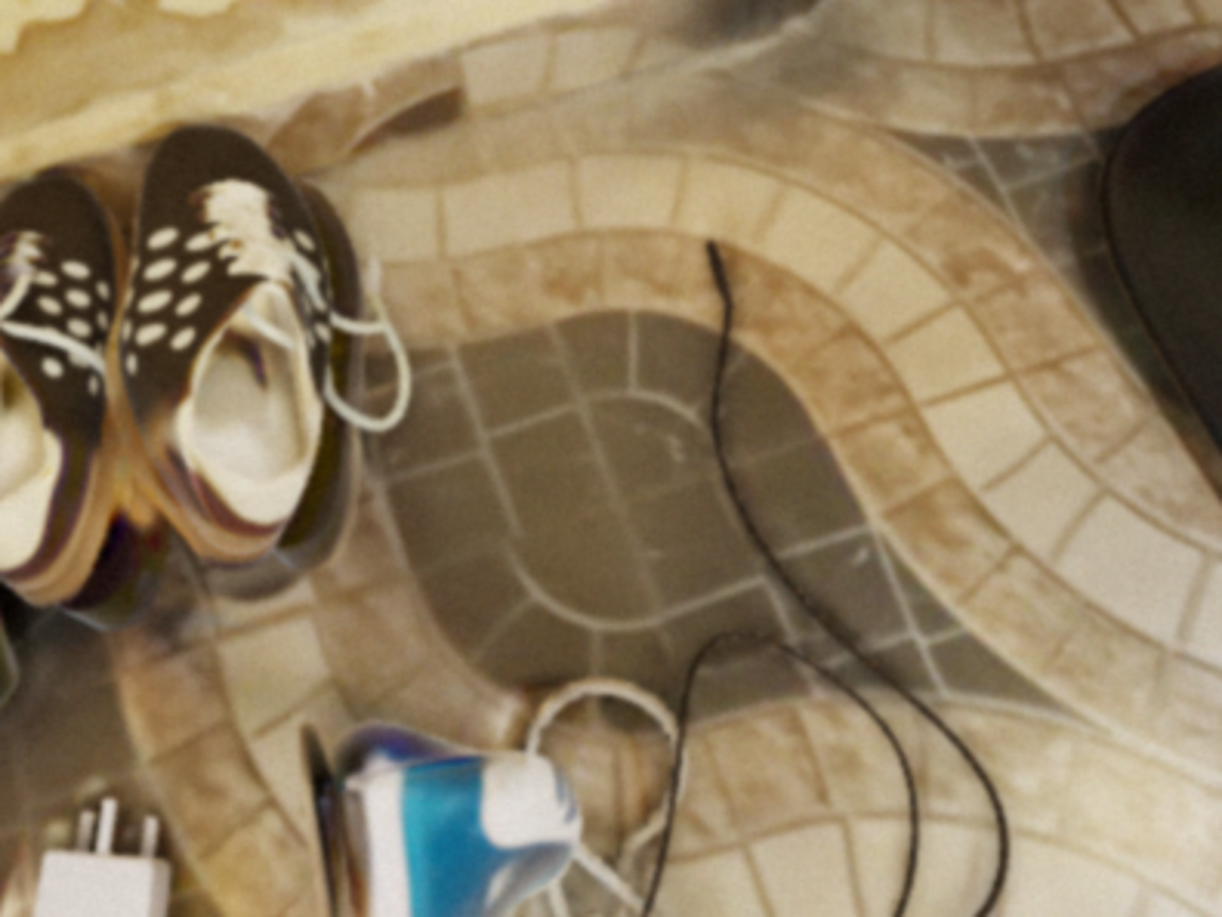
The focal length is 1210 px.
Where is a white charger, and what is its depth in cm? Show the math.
Location: (72, 893)
Opposite edges: (43, 859), (162, 859)
Span in the image = 162 − 43 = 119 px
True span ≈ 5.7 cm
Depth = focal length × true span / span in the image = 1210 × 5.7 / 119 = 58.0 cm
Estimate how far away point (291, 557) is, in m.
0.64
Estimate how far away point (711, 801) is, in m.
0.59
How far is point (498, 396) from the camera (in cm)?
69.7
